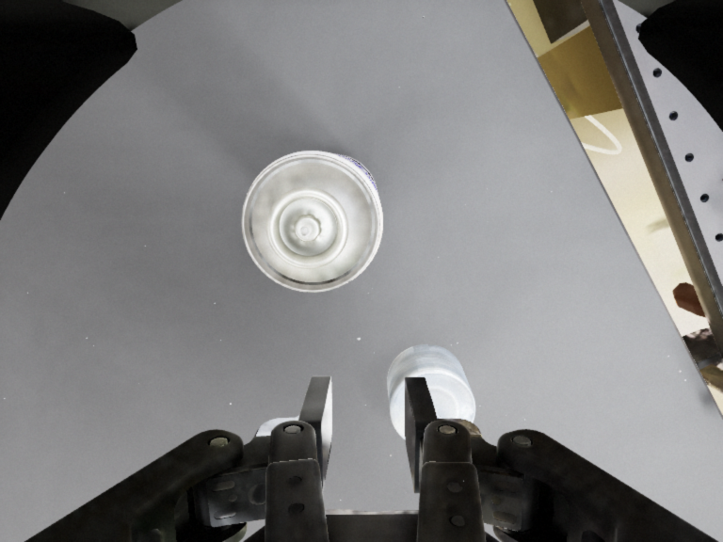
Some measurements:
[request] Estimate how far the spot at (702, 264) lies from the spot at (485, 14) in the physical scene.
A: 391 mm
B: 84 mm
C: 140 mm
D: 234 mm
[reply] D
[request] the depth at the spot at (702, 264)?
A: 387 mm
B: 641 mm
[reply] A
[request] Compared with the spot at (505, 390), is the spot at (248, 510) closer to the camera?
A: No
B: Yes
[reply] B
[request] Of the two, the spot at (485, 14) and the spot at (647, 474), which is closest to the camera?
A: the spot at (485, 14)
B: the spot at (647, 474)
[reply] A
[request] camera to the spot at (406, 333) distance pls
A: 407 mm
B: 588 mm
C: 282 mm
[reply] A
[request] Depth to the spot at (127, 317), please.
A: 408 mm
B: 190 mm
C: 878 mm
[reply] A
